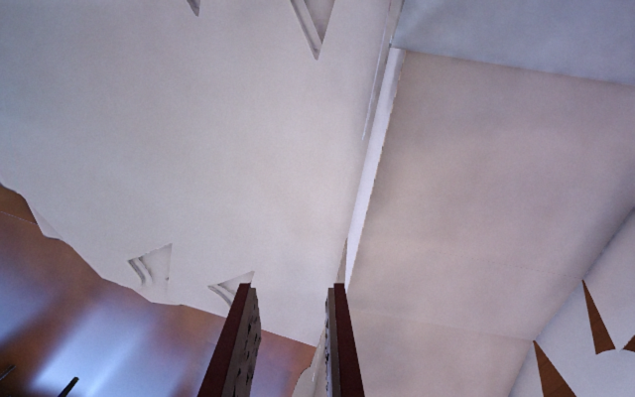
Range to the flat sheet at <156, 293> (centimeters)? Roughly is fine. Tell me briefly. Depth: 27 cm.
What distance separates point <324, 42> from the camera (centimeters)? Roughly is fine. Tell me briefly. 16 cm from the camera.
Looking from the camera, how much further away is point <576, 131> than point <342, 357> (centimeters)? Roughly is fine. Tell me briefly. 8 cm more distance.
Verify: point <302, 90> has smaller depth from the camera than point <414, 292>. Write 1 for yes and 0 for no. 1
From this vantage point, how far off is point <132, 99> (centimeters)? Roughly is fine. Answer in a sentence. It's roughly 19 cm from the lens.
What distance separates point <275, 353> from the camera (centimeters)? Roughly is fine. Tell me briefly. Estimated at 148 cm.
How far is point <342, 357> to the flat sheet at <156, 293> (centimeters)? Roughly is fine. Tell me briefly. roughly 25 cm
